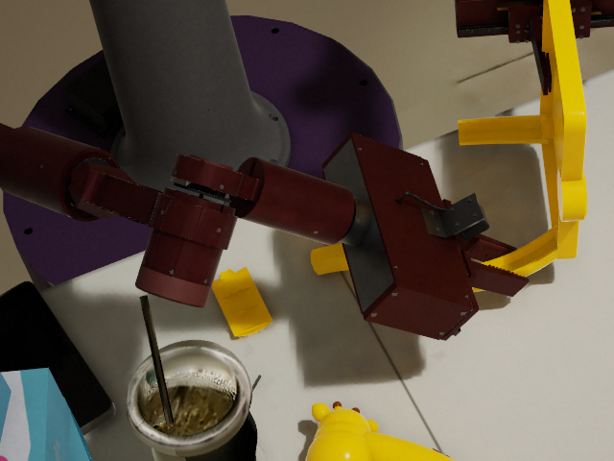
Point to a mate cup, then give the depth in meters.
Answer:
(194, 409), 1.019 meters

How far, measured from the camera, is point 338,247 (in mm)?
1202

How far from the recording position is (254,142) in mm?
1815

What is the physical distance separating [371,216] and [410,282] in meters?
0.067

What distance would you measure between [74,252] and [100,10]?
1.178ft

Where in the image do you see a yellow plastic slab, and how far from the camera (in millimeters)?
[243, 288], 1206 millimeters

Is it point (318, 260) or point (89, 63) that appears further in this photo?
point (89, 63)

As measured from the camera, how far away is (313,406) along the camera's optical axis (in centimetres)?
109.0

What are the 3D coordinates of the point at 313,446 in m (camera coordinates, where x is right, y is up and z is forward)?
(0.005, -0.167, 1.054)

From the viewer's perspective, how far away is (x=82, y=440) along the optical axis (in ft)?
3.333

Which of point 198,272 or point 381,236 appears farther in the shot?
point 381,236

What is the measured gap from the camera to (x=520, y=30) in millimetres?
1191

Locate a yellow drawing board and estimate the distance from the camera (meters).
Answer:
(567, 84), 1.010 meters

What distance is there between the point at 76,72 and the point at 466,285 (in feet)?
3.635

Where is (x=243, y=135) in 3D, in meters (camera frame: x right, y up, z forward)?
(-0.084, 0.124, 1.787)

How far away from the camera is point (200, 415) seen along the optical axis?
1.014 meters

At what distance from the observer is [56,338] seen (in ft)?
3.911

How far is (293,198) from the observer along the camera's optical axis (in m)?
0.999

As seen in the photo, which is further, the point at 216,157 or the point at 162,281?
the point at 216,157

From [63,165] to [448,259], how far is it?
1.015 ft
